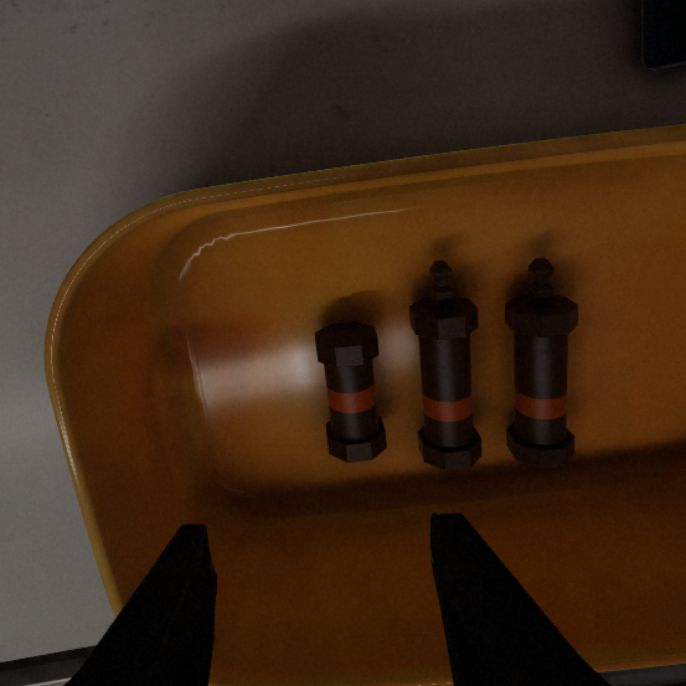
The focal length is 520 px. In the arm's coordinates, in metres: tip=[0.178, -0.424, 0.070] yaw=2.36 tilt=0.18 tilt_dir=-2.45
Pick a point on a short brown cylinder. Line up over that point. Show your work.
Short brown cylinder: at (352, 398)
Spot straight below the gripper: (308, 331)
Error right in the image ≈ 0.014 m
Error up in the image ≈ -0.018 m
Image right, in the arm's axes = (cos(yaw), sin(yaw)) = (cos(2.36), sin(2.36)) = (-0.710, 0.704)
Image up, in the arm's axes = (-sin(yaw), cos(yaw)) = (-0.704, -0.710)
Move = error right * image right + error up * image up = 0.014 * (-0.710, 0.704) + (-0.018) * (-0.704, -0.710) = (0.003, 0.023) m
Goal = tip + move = (0.178, -0.424) + (0.003, 0.023) = (0.181, -0.401) m
Distance to move = sqrt(0.003^2 + 0.023^2) = 0.023 m
Already lined up (within 0.02 m)? 0.023 >= 0.02, so no
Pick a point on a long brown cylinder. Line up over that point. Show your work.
Long brown cylinder: at (540, 365)
Spot straight below the gripper: (308, 331)
Error right in the image ≈ 0.081 m
Error up in the image ≈ -0.009 m
Image right, in the arm's axes = (cos(yaw), sin(yaw)) = (cos(2.36), sin(2.36)) = (-0.710, 0.704)
Image up, in the arm's axes = (-sin(yaw), cos(yaw)) = (-0.704, -0.710)
Move = error right * image right + error up * image up = 0.081 * (-0.710, 0.704) + (-0.009) * (-0.704, -0.710) = (-0.051, 0.063) m
Goal = tip + move = (0.178, -0.424) + (-0.051, 0.063) = (0.127, -0.361) m
Distance to move = sqrt((-0.051)^2 + 0.063^2) = 0.081 m
Already lined up (within 0.02 m)? 0.081 >= 0.02, so no
